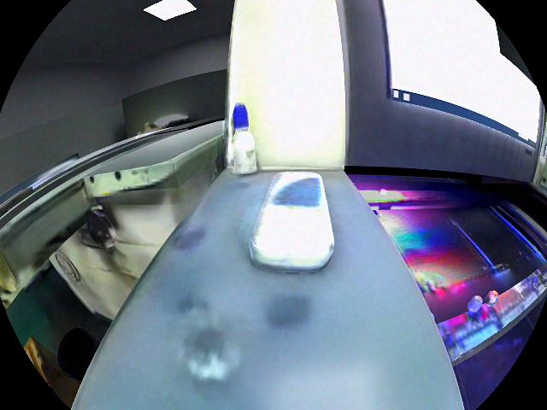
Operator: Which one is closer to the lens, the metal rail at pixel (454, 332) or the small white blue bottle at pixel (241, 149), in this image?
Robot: metal rail
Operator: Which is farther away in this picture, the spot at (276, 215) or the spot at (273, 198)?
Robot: spot at (273, 198)
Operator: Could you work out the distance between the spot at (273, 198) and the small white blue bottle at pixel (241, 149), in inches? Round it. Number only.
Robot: 4
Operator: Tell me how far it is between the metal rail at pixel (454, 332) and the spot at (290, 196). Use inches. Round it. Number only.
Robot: 7
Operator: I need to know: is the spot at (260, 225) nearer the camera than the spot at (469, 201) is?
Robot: yes
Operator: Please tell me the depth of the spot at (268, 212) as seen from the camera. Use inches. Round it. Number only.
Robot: 5
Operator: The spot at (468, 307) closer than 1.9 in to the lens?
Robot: no
